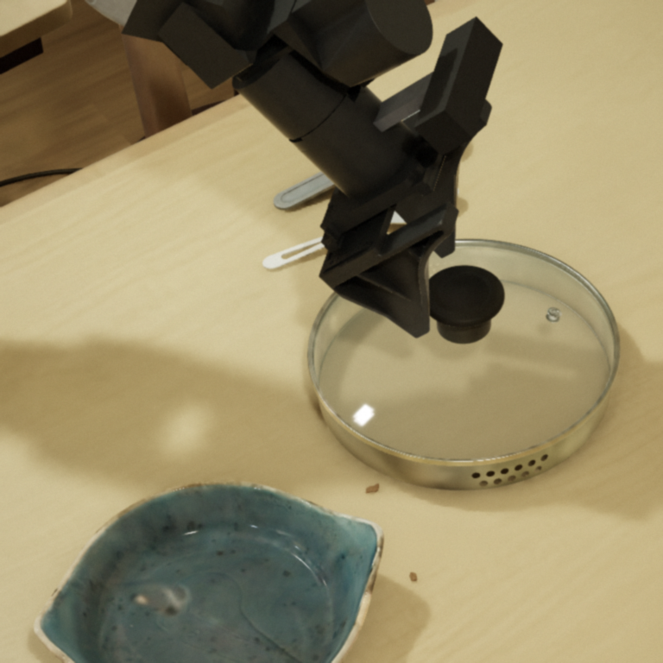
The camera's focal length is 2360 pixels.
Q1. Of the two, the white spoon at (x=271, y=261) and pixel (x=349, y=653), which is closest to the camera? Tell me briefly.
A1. Pixel (x=349, y=653) is closer.

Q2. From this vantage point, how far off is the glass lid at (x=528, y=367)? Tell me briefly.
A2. Somewhere near 5.0 ft.

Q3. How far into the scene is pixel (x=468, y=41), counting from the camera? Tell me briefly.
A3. I'd estimate 4.6 ft.

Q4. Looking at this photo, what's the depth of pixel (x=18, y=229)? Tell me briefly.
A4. Estimated at 5.6 ft.

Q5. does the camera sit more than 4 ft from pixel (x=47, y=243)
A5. Yes

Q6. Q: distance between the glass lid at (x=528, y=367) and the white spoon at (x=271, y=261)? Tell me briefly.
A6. It's about 0.8 ft.

